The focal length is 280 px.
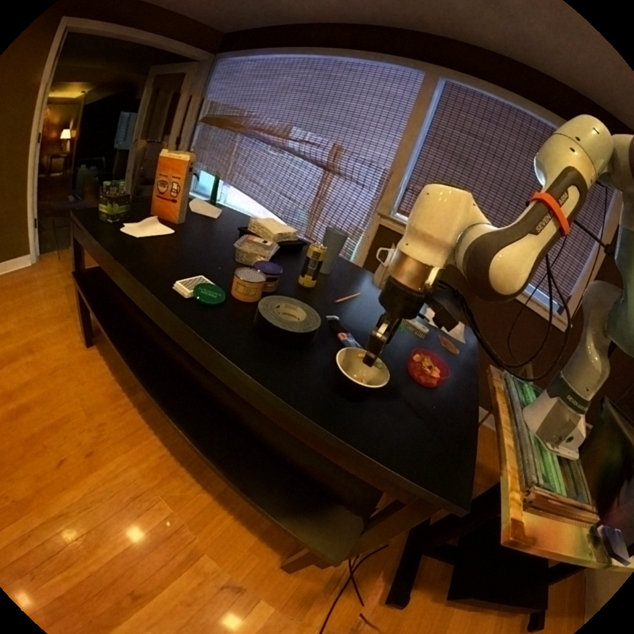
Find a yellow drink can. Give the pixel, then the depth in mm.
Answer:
[310,268], 885 mm

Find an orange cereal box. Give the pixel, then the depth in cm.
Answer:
(174, 204), 105.5 cm

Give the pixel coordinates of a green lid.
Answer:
(209,298)

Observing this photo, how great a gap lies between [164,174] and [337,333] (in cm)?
103.1

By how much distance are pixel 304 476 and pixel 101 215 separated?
4.076 ft

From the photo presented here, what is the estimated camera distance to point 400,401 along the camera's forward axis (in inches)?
23.03

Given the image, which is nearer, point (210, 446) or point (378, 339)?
point (378, 339)

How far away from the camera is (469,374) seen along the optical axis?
0.79 meters

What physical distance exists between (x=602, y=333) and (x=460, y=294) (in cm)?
39.5

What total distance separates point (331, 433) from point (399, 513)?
0.815 feet

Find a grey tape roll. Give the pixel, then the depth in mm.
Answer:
[279,325], 598 mm

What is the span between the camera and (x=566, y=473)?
16.72 inches

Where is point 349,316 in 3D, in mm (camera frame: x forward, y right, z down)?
(852, 98, -2)

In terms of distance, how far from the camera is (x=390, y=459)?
440 millimetres

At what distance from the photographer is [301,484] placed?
62.8 cm

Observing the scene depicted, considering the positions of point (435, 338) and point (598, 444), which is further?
point (435, 338)

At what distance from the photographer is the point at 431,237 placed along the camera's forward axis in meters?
0.38

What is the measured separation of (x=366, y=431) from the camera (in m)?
0.48

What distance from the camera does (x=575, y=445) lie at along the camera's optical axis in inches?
17.09

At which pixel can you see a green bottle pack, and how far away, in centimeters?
[115,208], 88.0 centimeters

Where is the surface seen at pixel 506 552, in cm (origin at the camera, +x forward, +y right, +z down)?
(69.1, 81.0, 98.3)

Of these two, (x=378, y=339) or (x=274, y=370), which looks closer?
(x=378, y=339)
